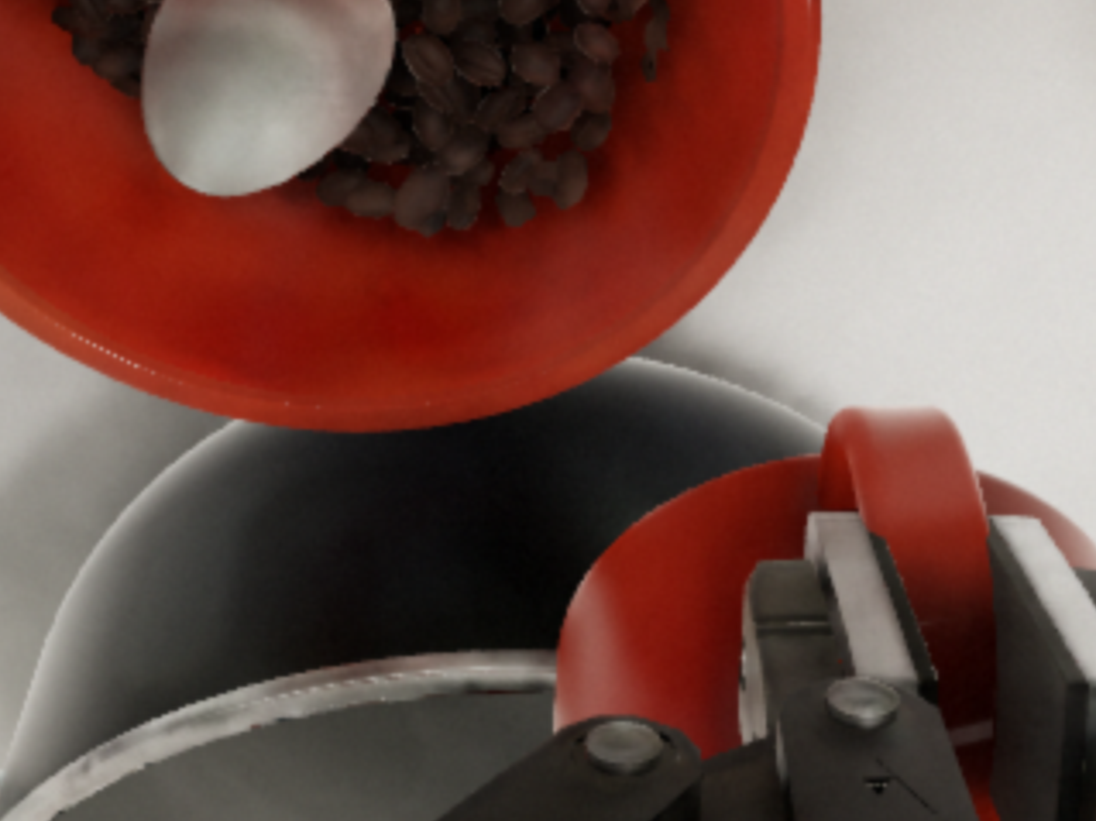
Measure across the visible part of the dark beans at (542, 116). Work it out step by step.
Actual size ~ 3.1 cm
Edge pixels: (527, 188), (562, 31)
Apparent size = sqrt((562 - 527)**2 + (188 - 31)**2) = 161 px
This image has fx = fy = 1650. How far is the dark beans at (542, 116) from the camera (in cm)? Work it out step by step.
Distance from the camera = focal length * actual size / apparent size = 1650 * 3.1 / 161 = 31.8 cm
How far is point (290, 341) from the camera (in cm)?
32.1
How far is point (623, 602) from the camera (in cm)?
20.8
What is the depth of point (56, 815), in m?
0.297
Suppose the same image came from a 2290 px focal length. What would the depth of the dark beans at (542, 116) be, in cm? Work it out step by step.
Distance from the camera = focal length * actual size / apparent size = 2290 * 3.1 / 161 = 44.1 cm
